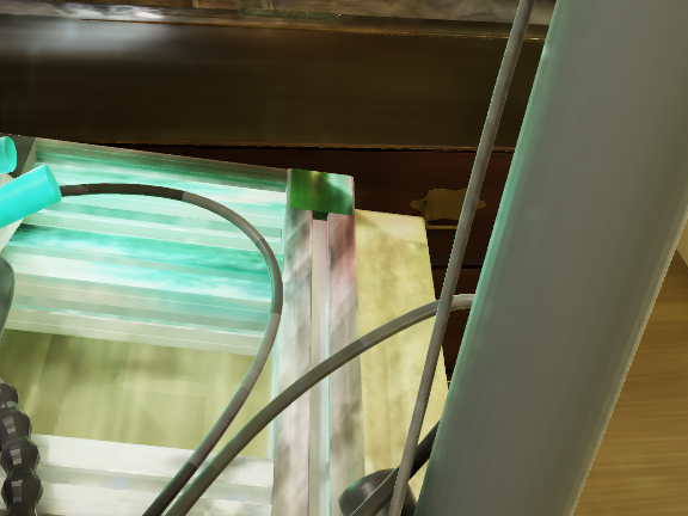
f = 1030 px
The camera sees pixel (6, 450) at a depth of 14 inches.
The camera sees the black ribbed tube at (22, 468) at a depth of 14 inches.
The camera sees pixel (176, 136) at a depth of 29 inches.
